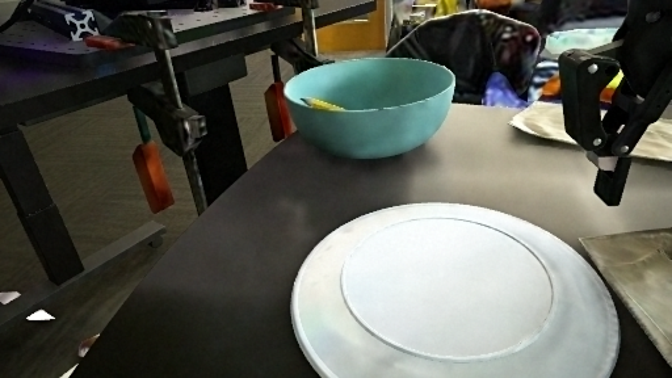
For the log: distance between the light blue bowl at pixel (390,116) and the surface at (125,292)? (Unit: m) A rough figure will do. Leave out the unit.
1.24

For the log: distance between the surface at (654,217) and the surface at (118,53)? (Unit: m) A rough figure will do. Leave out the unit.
0.46

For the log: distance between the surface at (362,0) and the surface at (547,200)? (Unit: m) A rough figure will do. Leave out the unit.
0.45

